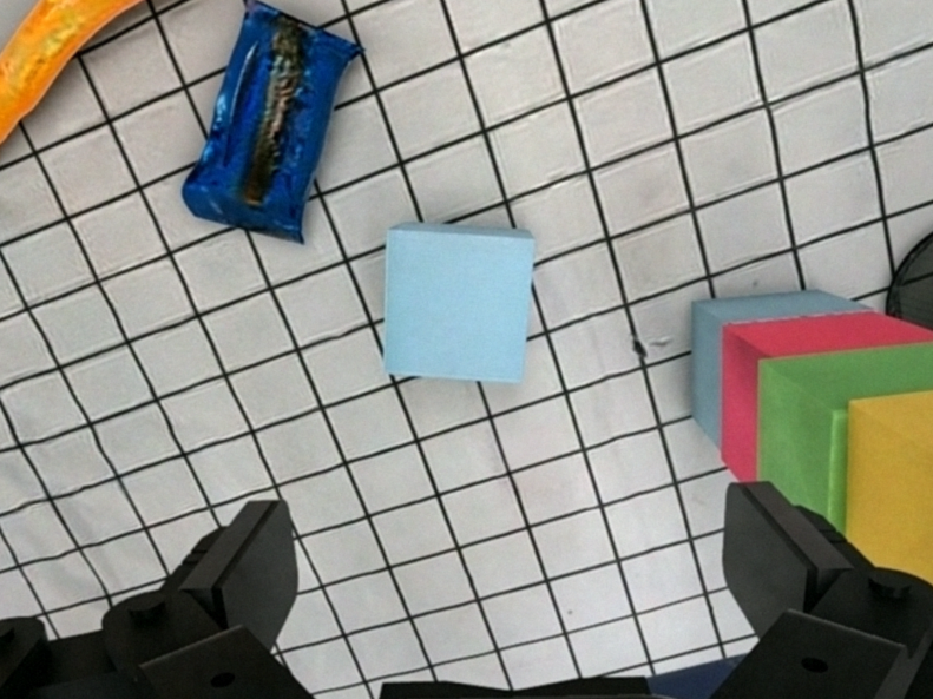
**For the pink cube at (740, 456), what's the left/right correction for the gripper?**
Roughly 114 mm right.

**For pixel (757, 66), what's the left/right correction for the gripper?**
Roughly 133 mm right.

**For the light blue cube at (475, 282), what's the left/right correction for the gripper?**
Roughly 10 mm left.

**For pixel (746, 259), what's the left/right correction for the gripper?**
Roughly 139 mm right.

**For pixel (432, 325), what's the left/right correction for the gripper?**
Roughly 31 mm left.

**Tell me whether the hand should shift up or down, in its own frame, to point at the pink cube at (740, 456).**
It's down in the gripper's frame.

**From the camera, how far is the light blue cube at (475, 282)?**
Maybe 351 mm.

